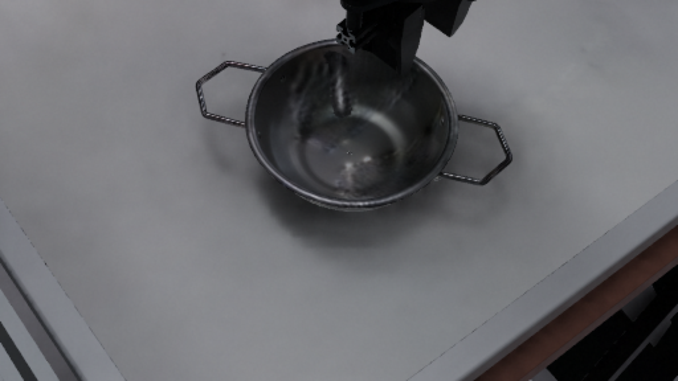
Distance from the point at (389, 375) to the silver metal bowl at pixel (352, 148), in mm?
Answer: 118 mm.
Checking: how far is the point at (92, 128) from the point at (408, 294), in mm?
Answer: 177 mm.
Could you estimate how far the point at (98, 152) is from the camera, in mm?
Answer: 472 mm.
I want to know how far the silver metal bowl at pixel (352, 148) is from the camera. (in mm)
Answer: 475 mm.
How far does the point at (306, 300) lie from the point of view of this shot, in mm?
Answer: 430 mm.
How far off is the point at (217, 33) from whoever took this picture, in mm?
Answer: 516 mm.
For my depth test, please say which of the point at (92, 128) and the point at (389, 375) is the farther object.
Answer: The point at (92, 128).
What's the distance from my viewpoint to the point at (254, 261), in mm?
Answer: 441 mm.
